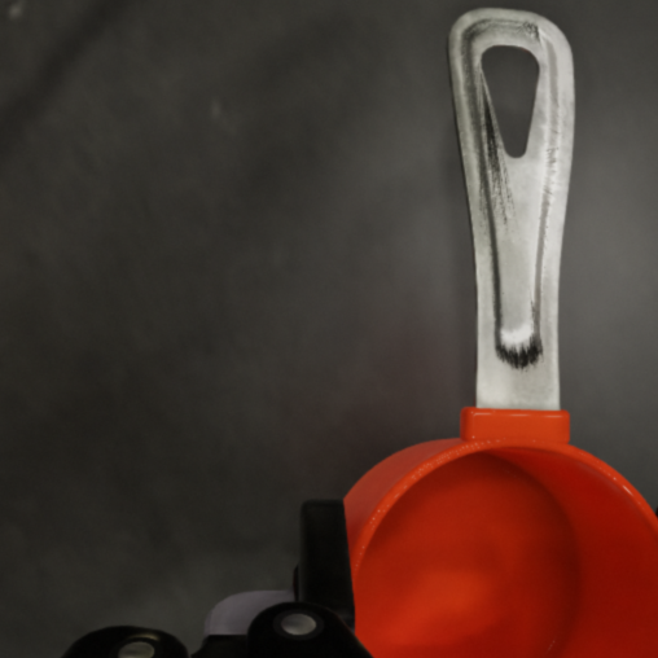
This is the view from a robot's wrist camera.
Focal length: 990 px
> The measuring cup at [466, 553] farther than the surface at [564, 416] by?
30 mm
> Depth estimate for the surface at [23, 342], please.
203 mm
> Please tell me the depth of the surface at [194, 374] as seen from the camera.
206 mm
